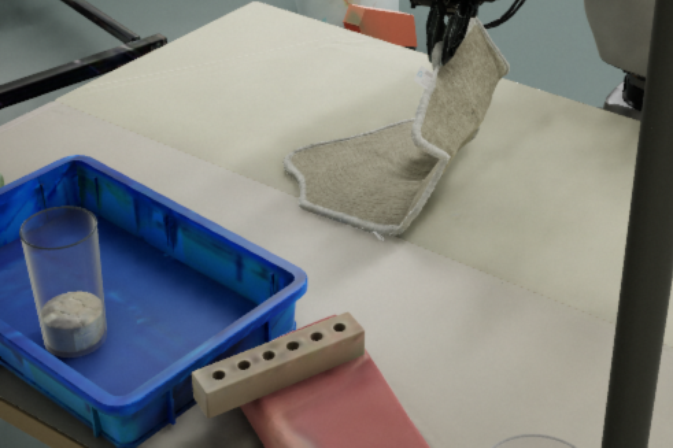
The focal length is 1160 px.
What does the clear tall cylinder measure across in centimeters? 6.1 centimeters
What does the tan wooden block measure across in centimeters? 4.2 centimeters
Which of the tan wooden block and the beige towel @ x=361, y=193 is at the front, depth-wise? The tan wooden block
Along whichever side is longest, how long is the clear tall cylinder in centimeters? 14.2 centimeters
